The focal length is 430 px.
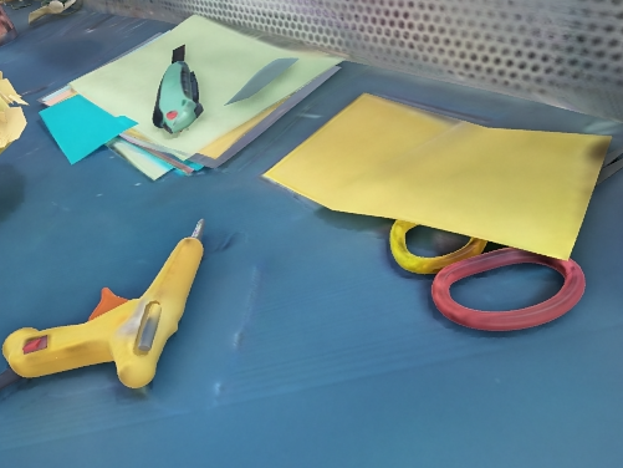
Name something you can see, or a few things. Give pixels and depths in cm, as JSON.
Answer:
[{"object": "yellow paper sheet", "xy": [402, 182], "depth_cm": 31.7}, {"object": "scissors", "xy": [444, 264], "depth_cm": 26.4}, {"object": "yellow hot glue gun", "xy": [132, 349], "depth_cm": 24.4}, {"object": "green paper sheet", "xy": [121, 82], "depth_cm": 54.9}]

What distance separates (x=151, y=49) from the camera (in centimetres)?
61.5

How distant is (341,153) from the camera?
1.214 ft

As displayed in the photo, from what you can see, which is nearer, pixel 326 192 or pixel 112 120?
pixel 326 192

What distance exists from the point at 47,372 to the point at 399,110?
339mm

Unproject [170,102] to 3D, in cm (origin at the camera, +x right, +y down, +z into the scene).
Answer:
(-14.2, -13.3, 44.4)

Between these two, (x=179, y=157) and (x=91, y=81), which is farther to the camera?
(x=91, y=81)

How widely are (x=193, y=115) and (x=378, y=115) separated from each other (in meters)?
0.185

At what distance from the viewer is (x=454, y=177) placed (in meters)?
0.309

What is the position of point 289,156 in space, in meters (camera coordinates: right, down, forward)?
(-0.019, -0.070, 0.389)

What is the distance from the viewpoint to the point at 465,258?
0.265m

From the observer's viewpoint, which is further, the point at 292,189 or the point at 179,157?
the point at 179,157

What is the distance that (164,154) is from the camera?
42.3 cm

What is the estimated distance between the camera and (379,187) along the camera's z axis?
0.318 metres

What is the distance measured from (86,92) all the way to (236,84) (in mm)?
209

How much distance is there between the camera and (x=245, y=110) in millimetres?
442

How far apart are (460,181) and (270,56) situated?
0.314 metres

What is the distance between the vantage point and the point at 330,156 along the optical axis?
1.220 feet
